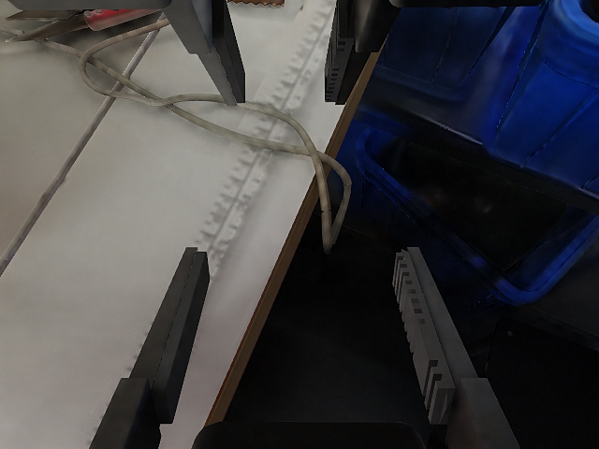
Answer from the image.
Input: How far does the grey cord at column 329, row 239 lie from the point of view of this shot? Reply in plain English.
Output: Estimated at 22.6 cm.
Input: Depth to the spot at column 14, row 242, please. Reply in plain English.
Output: 21.7 cm.
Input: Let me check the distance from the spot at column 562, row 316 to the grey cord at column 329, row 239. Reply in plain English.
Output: Close to 75.8 cm.
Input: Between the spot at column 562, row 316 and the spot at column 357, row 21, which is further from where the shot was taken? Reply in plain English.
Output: The spot at column 562, row 316 lies farther out.
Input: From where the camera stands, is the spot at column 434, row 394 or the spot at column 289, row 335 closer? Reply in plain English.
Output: The nearer one is the spot at column 434, row 394.
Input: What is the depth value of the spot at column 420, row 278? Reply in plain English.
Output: Approximately 13.7 cm.
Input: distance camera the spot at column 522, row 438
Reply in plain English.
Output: Roughly 58.1 cm.
